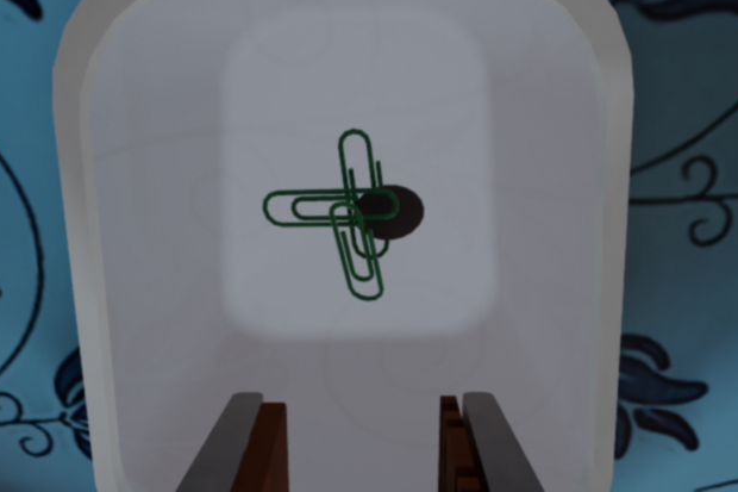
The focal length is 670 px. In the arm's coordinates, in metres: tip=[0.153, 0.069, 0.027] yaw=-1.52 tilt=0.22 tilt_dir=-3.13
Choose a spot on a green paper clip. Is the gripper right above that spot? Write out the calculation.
Green paper clip: at (336, 231)
Where the gripper would land: (368, 257)
Offset right in the image ~ -0.006 m
Offset up in the image ~ 0.006 m
Image right, in the arm's axes = (cos(yaw), sin(yaw)) = (cos(-1.52), sin(-1.52)) = (0.051, -0.999)
Image up, in the arm's axes = (-sin(yaw), cos(yaw)) = (0.999, 0.051)
Move = offset right * image right + offset up * image up = -0.006 * (0.051, -0.999) + 0.006 * (0.999, 0.051) = (0.006, 0.006) m
Goal = tip + move = (0.153, 0.069) + (0.006, 0.006) = (0.159, 0.075) m
Distance to move = sqrt(0.006**2 + 0.006**2) = 0.008 m
Lined up (within 0.02 m)? 0.008 < 0.02, so yes
